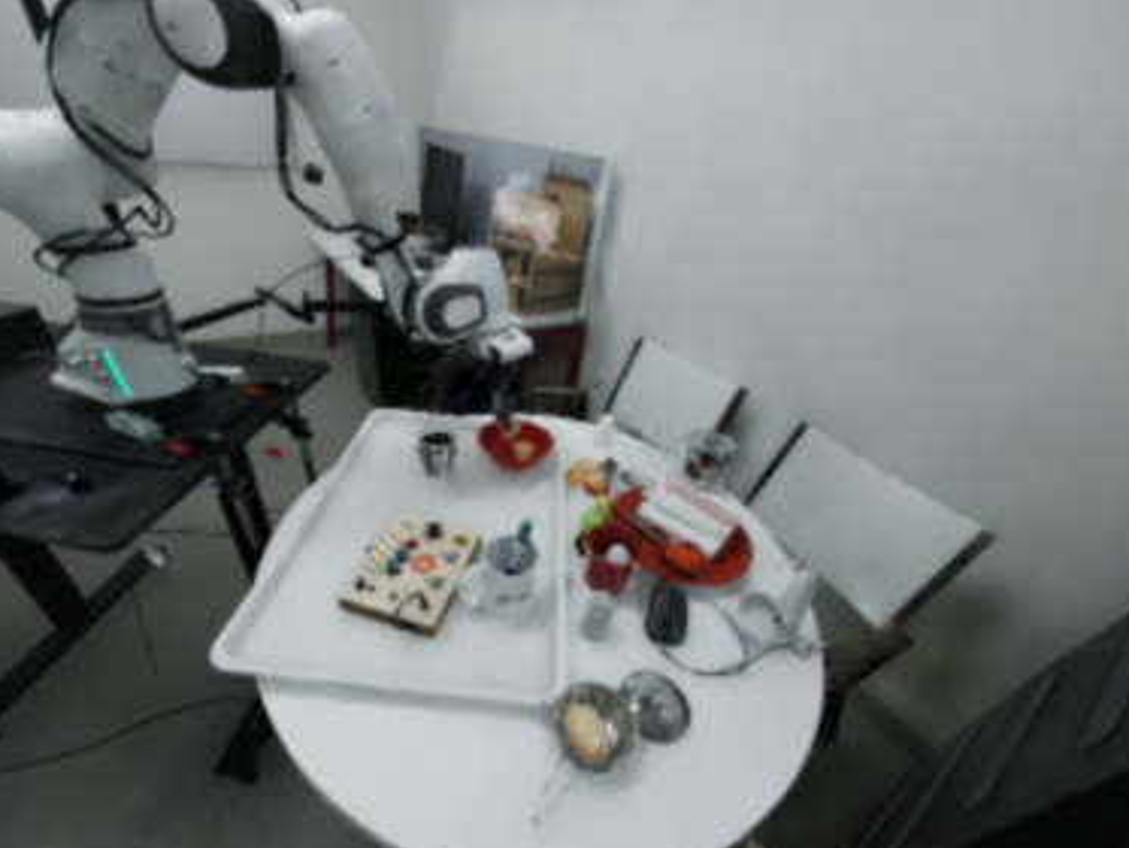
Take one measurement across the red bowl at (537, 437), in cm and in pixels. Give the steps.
Actual size ≈ 15.7 cm
Edge pixels: (482, 445), (553, 445)
Size in pixels = 553 - 482 = 71 px
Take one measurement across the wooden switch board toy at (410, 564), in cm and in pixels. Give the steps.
Actual size ≈ 18.4 cm
Edge pixels: (382, 623), (434, 518)
Size in pixels = √((434 - 382)² + (623 - 518)²) = 117 px
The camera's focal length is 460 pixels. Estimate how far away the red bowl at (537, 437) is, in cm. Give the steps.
Depth = focal length · actual size / size in pixels = 460 · 15.7 / 71 = 101.7 cm
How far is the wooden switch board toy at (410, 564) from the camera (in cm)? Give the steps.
Depth = focal length · actual size / size in pixels = 460 · 18.4 / 117 = 72.3 cm
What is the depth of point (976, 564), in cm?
106.5
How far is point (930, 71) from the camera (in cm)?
93.7
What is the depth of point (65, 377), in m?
0.79
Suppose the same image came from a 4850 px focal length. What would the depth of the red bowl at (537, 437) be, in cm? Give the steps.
Depth = focal length · actual size / size in pixels = 4850 · 15.7 / 71 = 1072.5 cm
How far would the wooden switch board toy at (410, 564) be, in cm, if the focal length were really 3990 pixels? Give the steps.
Depth = focal length · actual size / size in pixels = 3990 · 18.4 / 117 = 627.5 cm
